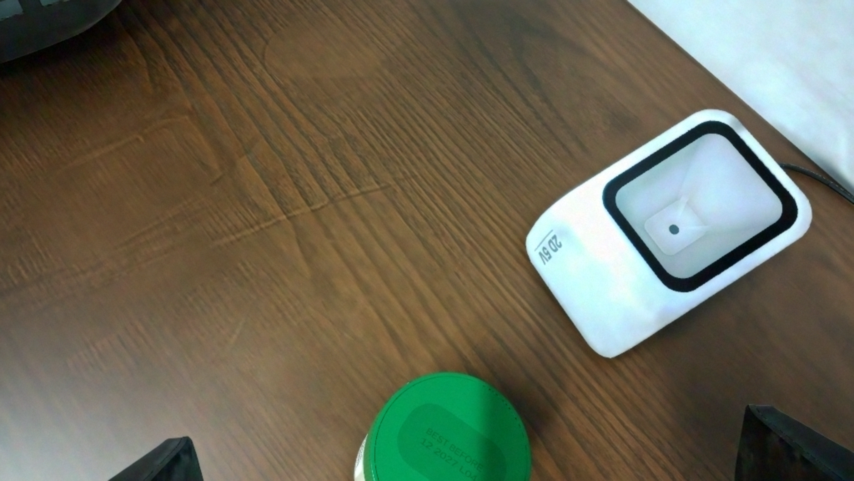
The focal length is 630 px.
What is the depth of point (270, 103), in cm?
41.3
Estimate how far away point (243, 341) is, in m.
0.343
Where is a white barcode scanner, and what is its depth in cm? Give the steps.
Location: (717, 225)
Opposite edges: (556, 298), (772, 158)
Size in pixels = √((772 - 556)² + (298 - 158)²) = 257 px
True size ≈ 14.0 cm
Depth = focal length · true size / size in pixels = 630 · 14.0 / 257 = 34.3 cm
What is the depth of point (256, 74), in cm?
42.1
